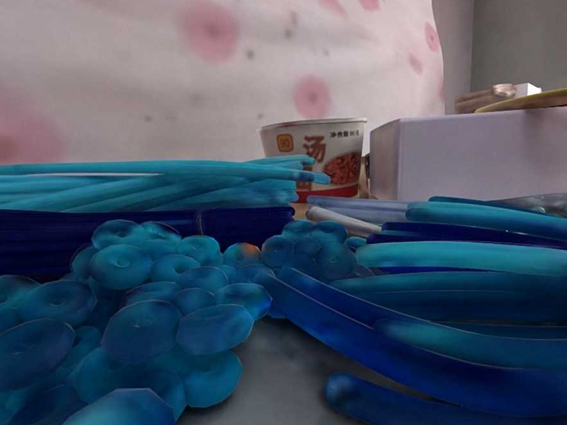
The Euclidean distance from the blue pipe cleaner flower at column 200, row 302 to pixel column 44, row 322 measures 3.2 centimeters.
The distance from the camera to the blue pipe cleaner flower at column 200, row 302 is 6.4 centimeters.
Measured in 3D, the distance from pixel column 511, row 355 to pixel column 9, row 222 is 17.5 centimeters.
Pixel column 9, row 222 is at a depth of 11.9 centimeters.
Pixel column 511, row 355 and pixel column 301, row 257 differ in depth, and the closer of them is pixel column 511, row 355.
